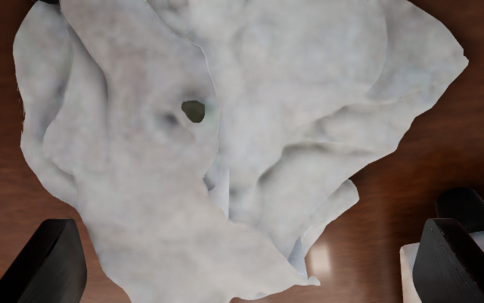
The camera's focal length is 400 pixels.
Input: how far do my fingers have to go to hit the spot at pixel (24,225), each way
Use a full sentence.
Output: Reaching the spot at pixel (24,225) means the fingers travel 9.5 centimetres to the left, 3.8 centimetres down and 4.4 centimetres forward.
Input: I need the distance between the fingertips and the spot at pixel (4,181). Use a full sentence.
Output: The spot at pixel (4,181) lies roughly 9.7 centimetres from the fingertips.
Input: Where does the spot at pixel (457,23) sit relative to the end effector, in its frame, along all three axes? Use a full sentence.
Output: For the jaws to reach the spot at pixel (457,23), they need to travel 5.5 centimetres to the right, 5.0 centimetres up and 1.6 centimetres forward.
